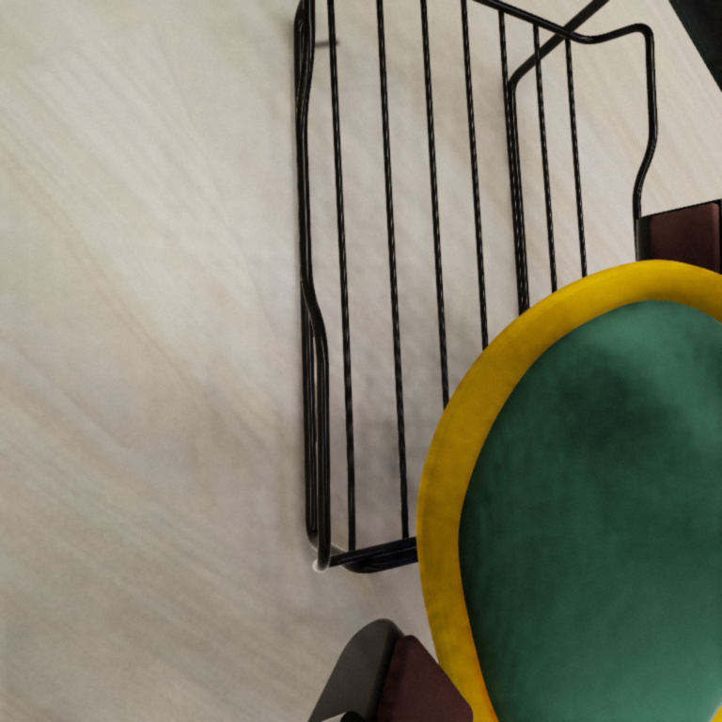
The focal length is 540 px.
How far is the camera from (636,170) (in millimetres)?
287

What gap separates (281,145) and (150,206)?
0.176ft

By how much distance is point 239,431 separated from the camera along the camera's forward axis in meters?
0.18

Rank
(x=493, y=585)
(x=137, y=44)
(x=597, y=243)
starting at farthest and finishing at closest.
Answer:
1. (x=597, y=243)
2. (x=137, y=44)
3. (x=493, y=585)

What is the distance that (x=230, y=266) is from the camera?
184 millimetres

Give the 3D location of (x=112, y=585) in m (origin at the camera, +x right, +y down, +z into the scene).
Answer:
(-0.074, 0.067, 0.160)

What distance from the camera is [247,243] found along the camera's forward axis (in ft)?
0.61

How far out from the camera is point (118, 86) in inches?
6.82

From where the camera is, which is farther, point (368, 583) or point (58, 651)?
point (368, 583)

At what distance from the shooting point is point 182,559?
16.9 centimetres

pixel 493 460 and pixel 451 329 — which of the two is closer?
pixel 493 460

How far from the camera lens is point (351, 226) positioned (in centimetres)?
20.6

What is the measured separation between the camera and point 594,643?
10.5 cm

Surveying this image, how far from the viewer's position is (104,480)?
161 mm

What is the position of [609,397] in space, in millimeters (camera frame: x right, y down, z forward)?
(51, 7, 109)

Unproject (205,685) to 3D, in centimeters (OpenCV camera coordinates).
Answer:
(-4.9, 10.2, 16.8)

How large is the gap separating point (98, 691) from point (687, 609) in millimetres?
158

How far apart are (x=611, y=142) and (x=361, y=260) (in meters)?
0.17

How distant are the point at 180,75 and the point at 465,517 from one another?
170mm

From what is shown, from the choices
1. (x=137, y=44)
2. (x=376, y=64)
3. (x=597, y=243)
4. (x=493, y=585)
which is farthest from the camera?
(x=597, y=243)

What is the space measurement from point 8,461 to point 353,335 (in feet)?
0.38

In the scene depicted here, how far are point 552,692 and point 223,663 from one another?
0.362 ft
